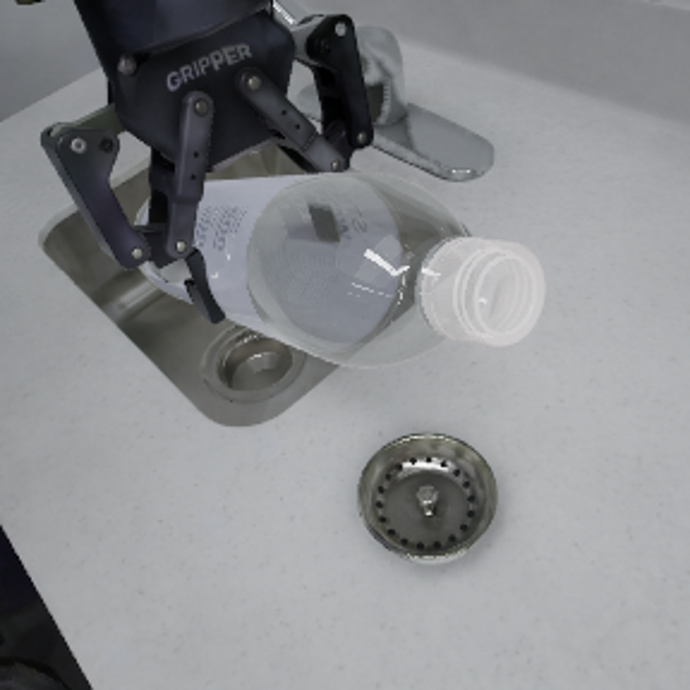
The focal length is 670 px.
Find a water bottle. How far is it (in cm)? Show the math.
Pixel: (288, 240)
Endpoints: (305, 351), (342, 172)
Span in the image = sqrt((342 - 305)^2 + (351 - 172)^2) = 183 px
Real span ≈ 6.5 cm
Distance = focal length * real span / span in the image = 670 * 6.5 / 183 = 23.8 cm
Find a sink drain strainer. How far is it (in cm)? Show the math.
Pixel: (439, 487)
Endpoints: (381, 450), (476, 546)
Span in the image = sqrt((476 - 381)^2 + (546 - 450)^2) = 135 px
Real span ≈ 8.0 cm
Distance = focal length * real span / span in the image = 670 * 8.0 / 135 = 39.7 cm
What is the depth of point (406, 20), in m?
0.764
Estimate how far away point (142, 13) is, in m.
0.233
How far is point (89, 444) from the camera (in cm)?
48.9
